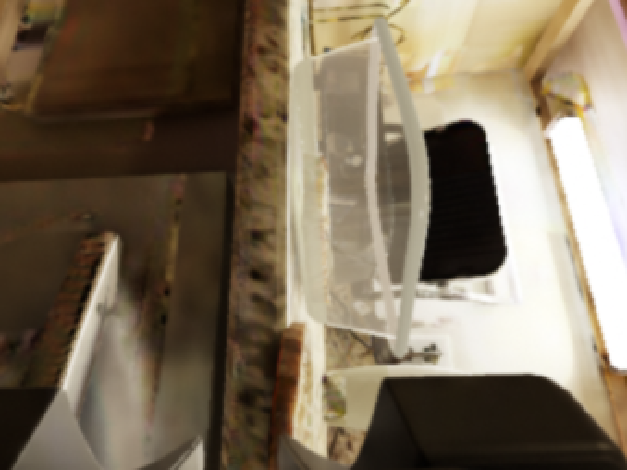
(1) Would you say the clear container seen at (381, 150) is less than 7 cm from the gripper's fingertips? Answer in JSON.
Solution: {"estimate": false}
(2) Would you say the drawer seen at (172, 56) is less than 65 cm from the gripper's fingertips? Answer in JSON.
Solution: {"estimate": true}
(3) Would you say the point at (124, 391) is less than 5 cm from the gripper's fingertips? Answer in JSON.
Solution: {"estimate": false}
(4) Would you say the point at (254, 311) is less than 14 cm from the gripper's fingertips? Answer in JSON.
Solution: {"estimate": true}
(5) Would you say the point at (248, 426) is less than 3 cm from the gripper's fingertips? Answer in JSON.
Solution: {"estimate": false}
